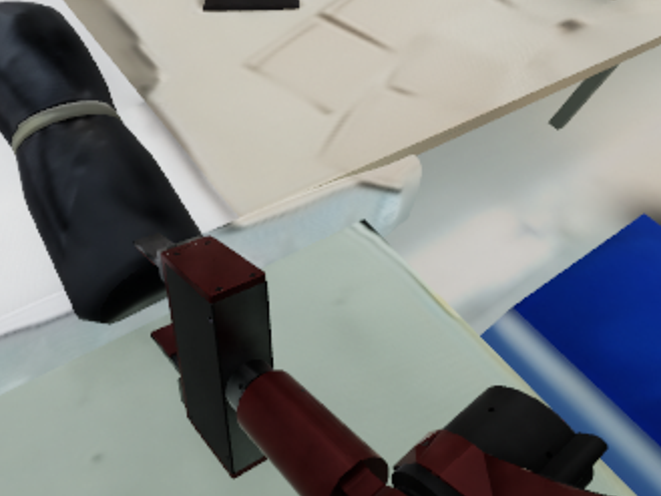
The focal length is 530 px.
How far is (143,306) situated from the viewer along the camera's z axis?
51.8cm

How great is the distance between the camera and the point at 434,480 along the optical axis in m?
0.276

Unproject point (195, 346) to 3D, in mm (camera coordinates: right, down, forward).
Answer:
(-102, 69, 370)

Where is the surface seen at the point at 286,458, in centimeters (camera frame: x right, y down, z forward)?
(-3.2, 11.7, 30.9)

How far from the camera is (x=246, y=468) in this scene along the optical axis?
0.403 metres

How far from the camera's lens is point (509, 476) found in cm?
26.5

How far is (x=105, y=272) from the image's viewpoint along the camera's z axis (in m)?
0.459

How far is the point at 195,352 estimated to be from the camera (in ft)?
1.229

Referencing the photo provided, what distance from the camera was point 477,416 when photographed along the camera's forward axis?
0.304 metres

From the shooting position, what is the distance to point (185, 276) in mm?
343

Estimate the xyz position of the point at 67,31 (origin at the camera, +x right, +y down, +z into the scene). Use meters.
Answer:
(-0.363, -0.294, 0.641)

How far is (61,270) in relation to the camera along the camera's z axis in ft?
1.546
